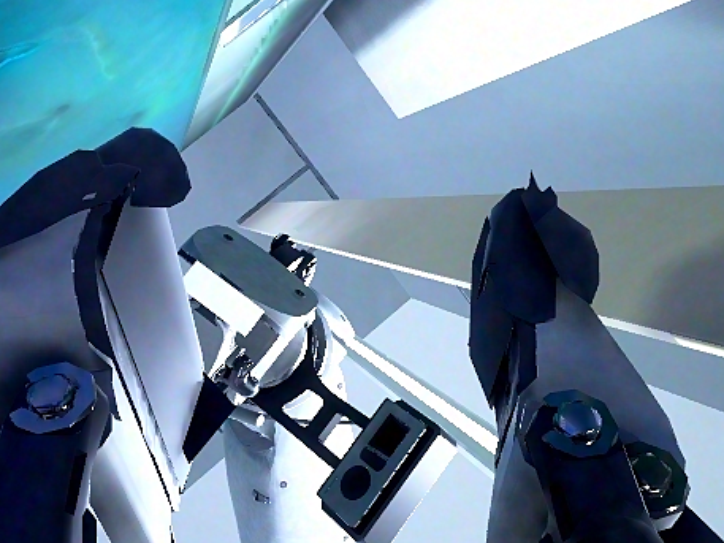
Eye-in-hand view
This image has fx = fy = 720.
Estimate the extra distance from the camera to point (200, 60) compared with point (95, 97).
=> roughly 35.2 centimetres
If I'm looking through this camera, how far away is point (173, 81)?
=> roughly 120.1 centimetres
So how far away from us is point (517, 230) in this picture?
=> roughly 11.4 centimetres
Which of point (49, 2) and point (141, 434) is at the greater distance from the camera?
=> point (49, 2)
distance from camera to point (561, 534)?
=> roughly 7.4 centimetres
